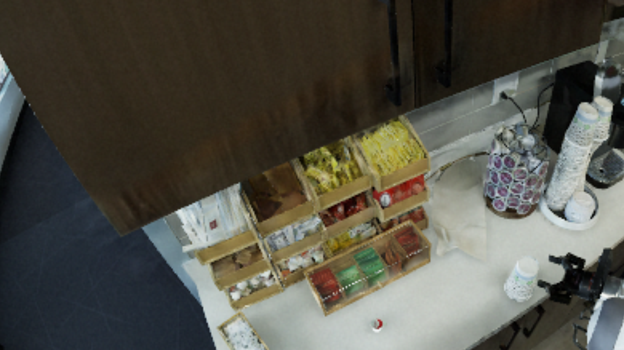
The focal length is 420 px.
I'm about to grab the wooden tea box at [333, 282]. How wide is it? 13.9 cm
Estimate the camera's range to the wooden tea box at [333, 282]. 114.8 cm
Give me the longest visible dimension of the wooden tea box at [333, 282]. 36.4 cm
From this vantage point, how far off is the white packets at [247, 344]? 108.7 cm
